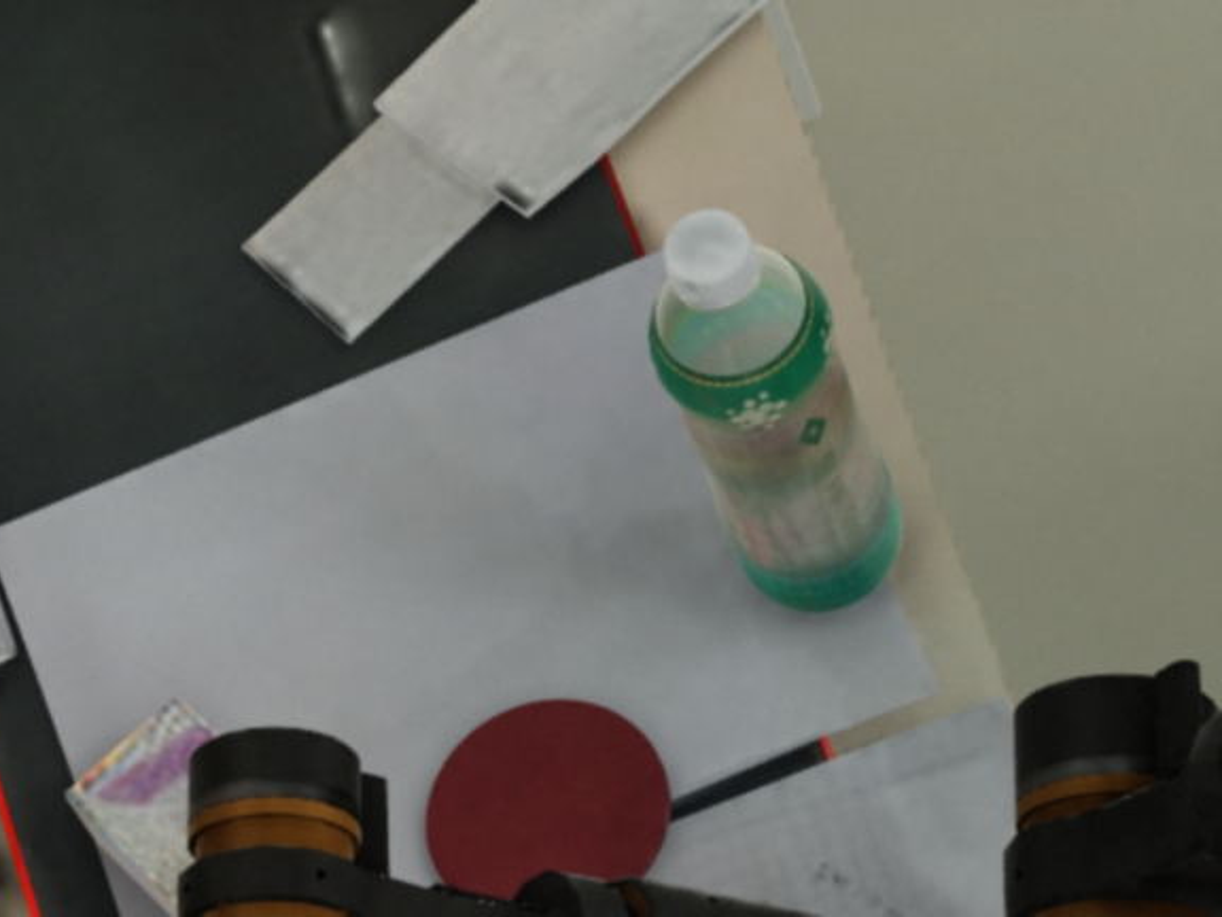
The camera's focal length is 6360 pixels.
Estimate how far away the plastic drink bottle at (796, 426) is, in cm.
217.2
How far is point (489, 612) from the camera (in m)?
2.29
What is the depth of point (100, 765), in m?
2.26
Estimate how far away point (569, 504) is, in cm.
230.5
